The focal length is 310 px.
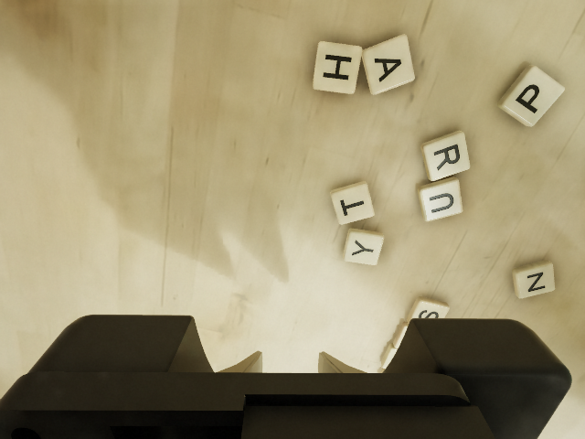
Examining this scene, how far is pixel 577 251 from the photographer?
17.0cm

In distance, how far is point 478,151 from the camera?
15.2cm

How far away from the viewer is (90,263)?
0.192 m

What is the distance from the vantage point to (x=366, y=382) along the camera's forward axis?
4.0 centimetres

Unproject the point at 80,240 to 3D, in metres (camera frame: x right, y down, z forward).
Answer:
(-0.125, 0.012, 0.186)

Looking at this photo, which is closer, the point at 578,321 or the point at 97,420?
the point at 97,420

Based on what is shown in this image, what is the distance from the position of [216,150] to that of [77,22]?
3.15 inches

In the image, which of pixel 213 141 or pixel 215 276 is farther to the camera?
pixel 215 276

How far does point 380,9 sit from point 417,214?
0.317 feet

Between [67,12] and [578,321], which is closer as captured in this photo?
[67,12]

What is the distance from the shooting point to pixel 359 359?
21.1cm

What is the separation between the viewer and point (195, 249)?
18.4 centimetres

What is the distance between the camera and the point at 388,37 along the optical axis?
13.5 cm

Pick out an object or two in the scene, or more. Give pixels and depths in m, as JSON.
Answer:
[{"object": "letter tile", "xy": [389, 56], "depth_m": 0.134}]

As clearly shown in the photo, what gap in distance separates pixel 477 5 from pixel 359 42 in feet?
0.159

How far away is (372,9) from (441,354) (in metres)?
0.138

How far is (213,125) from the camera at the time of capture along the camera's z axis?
0.507 feet

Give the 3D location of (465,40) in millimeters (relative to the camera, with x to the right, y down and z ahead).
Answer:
(74, -76, 134)
